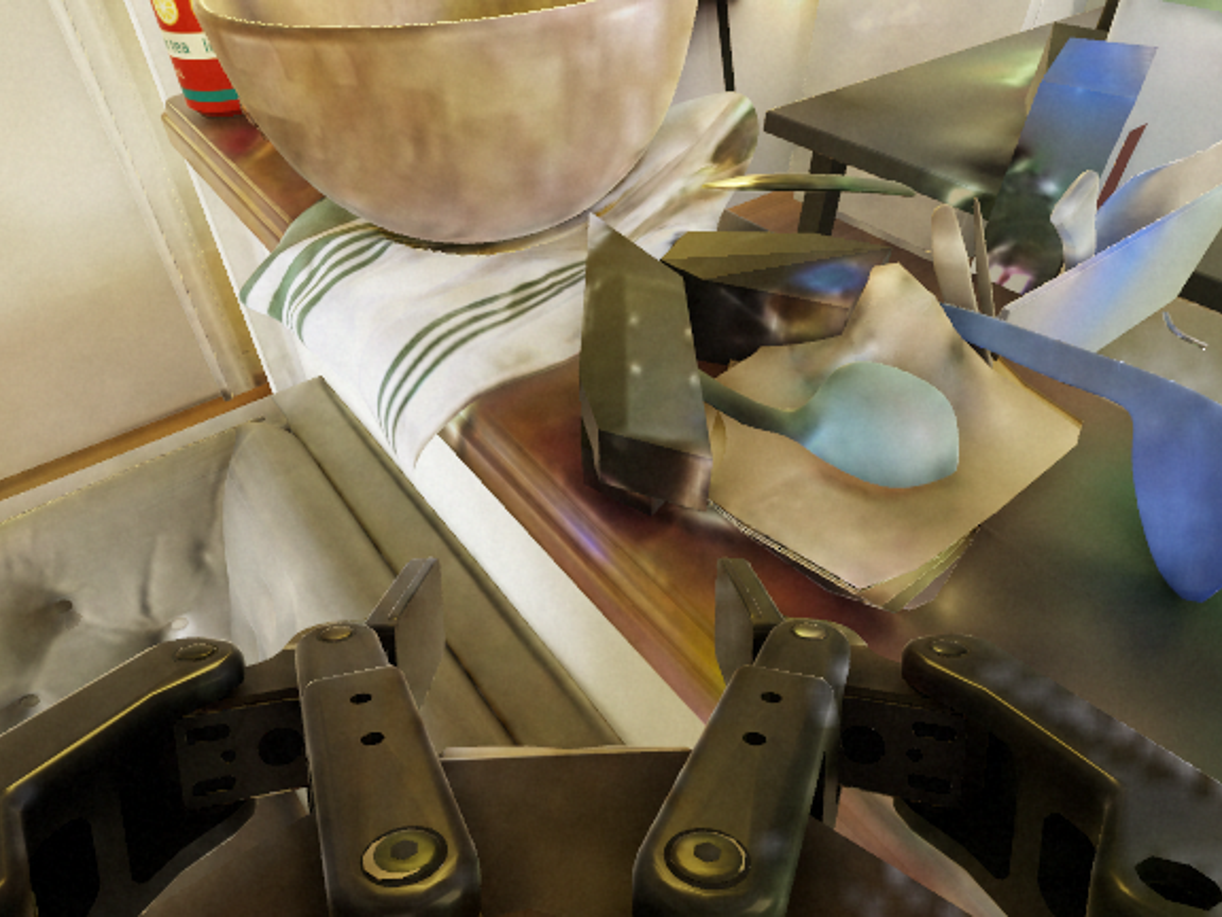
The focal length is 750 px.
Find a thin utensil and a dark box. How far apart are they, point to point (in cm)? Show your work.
Thin utensil: at (786, 185), depth ~ 41.9 cm
Dark box: at (658, 391), depth ~ 29.4 cm
Offset across the image ~ 15.0 cm
Depth offset = 41.9 - 29.4 = 12.5 cm
Distance = sqrt(offset across the image**2 + depth offset**2) = sqrt(15.0**2 + 12.5**2) = 19.5 cm
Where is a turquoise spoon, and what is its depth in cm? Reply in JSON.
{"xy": [870, 438], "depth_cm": 30.8}
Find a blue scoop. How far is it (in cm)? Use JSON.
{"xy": [1212, 482], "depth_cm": 26.6}
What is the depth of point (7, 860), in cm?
6.7
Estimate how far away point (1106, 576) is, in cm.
28.6
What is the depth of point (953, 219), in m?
0.35
